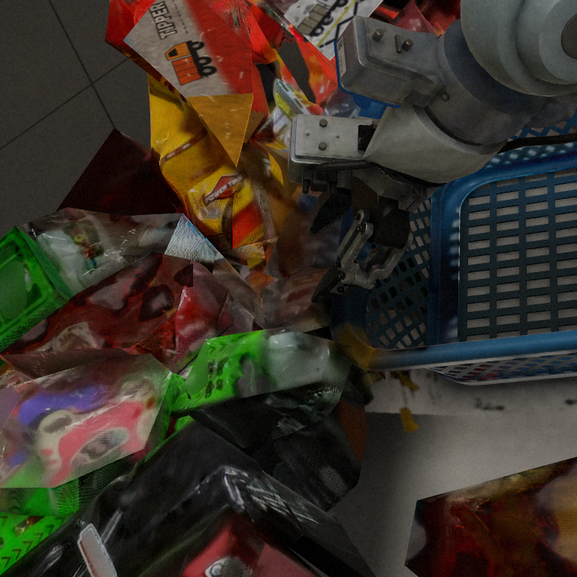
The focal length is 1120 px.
| the point at (x=551, y=253) z distance from camera | 1013 mm |
| the blue plastic basket @ (x=440, y=354) distance from viewpoint | 839 mm |
| depth reading for the red toy package @ (x=187, y=37) | 884 mm |
